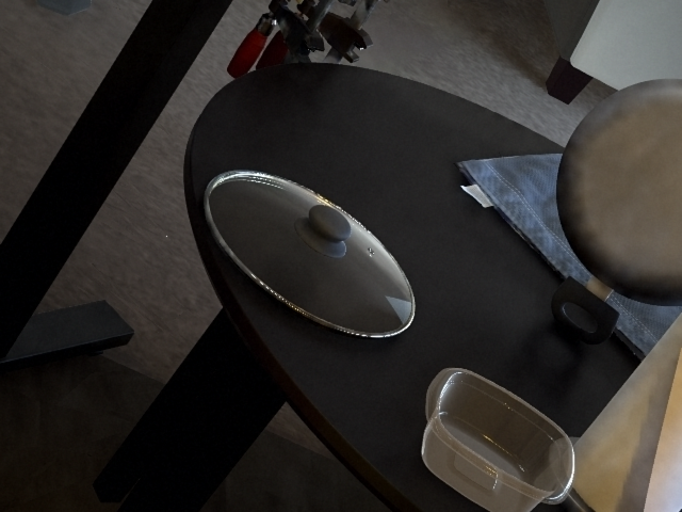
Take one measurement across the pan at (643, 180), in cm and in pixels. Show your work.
Physical size ~ 27.1 cm
Opposite edges: (616, 91), (616, 324)
Size in pixels = 324 - 91 = 233 px
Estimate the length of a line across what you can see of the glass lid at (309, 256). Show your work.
Physical size ~ 26.8 cm
Opposite edges: (206, 188), (410, 323)
Size in pixels = sqrt((410 - 206)**2 + (323 - 188)**2) = 245 px
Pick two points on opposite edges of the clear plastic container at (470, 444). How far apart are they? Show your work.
Physical size ~ 17.3 cm
Opposite edges: (425, 405), (568, 494)
Size in pixels = sqrt((568 - 425)**2 + (494 - 405)**2) = 168 px
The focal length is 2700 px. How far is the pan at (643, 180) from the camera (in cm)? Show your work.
Depth = focal length * physical size / size in pixels = 2700 * 27.1 / 233 = 314.0 cm
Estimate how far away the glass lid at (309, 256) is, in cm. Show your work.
Depth = focal length * physical size / size in pixels = 2700 * 26.8 / 245 = 295.3 cm
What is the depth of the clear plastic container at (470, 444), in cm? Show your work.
Depth = focal length * physical size / size in pixels = 2700 * 17.3 / 168 = 278.0 cm
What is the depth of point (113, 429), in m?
3.914
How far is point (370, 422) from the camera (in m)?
2.785
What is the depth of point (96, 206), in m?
3.670
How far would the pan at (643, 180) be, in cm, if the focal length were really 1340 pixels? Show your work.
Depth = focal length * physical size / size in pixels = 1340 * 27.1 / 233 = 155.9 cm
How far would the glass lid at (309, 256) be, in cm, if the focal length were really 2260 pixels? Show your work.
Depth = focal length * physical size / size in pixels = 2260 * 26.8 / 245 = 247.2 cm
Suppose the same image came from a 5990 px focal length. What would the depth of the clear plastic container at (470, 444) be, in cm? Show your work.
Depth = focal length * physical size / size in pixels = 5990 * 17.3 / 168 = 616.8 cm
